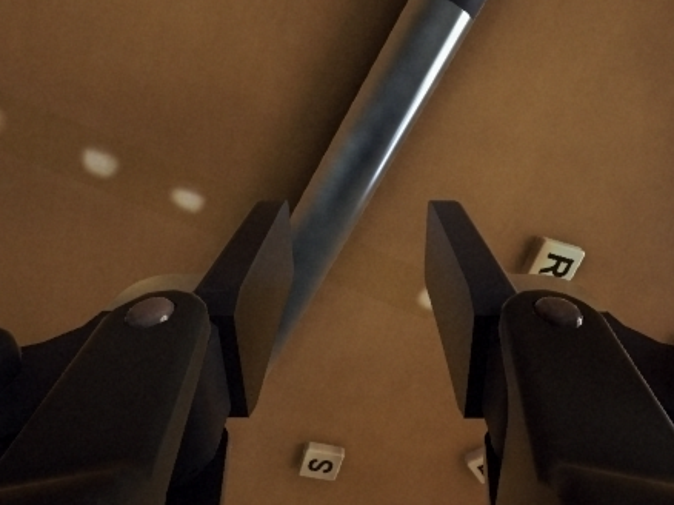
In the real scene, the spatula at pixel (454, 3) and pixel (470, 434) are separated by 19.3 centimetres, point to point.
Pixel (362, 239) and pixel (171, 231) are 7.3 centimetres apart.
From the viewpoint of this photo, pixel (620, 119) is 11.9 centimetres away.
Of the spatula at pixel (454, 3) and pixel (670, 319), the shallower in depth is the spatula at pixel (454, 3).
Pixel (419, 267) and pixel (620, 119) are 9.1 centimetres apart.
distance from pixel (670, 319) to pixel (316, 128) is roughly 17.3 centimetres
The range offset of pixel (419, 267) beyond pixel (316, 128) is 2.7 centimetres.
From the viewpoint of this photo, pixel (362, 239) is 14.8 centimetres away.
